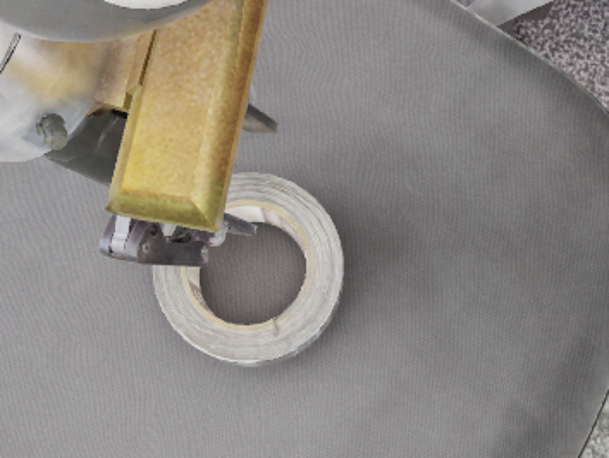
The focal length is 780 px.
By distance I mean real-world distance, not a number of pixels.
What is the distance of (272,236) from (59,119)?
0.273 meters

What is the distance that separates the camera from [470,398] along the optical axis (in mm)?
531

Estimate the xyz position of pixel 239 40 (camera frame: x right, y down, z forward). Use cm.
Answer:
(-2.4, -6.9, 28.4)

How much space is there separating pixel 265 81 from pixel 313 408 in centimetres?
23.1

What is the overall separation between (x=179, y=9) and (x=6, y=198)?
43.6cm

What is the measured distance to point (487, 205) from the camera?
547mm

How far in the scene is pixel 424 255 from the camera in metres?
0.543

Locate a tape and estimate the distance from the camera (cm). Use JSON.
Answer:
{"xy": [262, 341], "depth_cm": 48.8}

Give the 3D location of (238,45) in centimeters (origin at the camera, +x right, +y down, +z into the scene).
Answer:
(-2.4, -6.7, 28.3)

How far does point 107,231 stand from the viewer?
1.263 feet

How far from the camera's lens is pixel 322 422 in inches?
20.64

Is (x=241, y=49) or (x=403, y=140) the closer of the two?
(x=241, y=49)

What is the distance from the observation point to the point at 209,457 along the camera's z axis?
0.519 m

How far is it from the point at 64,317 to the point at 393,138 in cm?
26.3

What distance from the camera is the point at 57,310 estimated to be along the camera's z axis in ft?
1.792

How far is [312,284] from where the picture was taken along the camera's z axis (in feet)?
1.621

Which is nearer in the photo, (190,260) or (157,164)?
(157,164)

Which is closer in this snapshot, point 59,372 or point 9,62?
point 9,62
